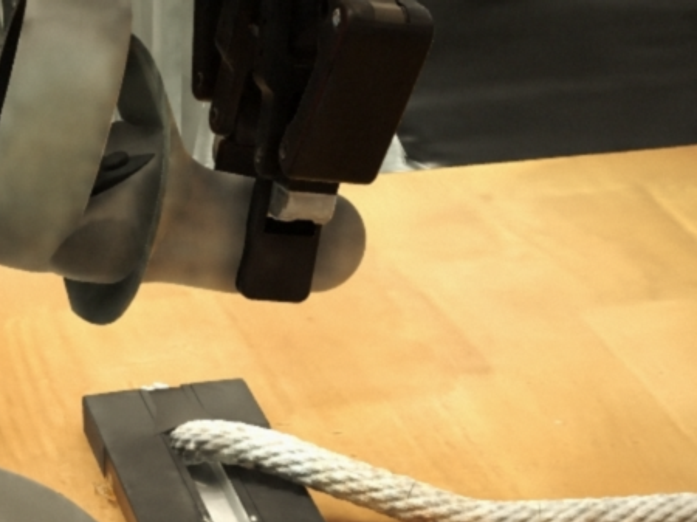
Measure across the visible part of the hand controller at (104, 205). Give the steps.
True size ≈ 9.5 cm
Edges: (89, 321), (131, 13)
Size in the image = √((131 − 89)² + (321 − 13)²) = 311 px
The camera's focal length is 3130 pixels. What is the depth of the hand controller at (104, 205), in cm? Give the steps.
Depth = focal length × true size ÷ size in the image = 3130 × 9.5 ÷ 311 = 95.6 cm
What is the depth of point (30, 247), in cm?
90.6
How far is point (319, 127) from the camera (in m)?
0.881
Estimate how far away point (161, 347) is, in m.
1.384
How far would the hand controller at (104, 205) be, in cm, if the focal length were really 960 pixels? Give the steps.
Depth = focal length × true size ÷ size in the image = 960 × 9.5 ÷ 311 = 29.3 cm
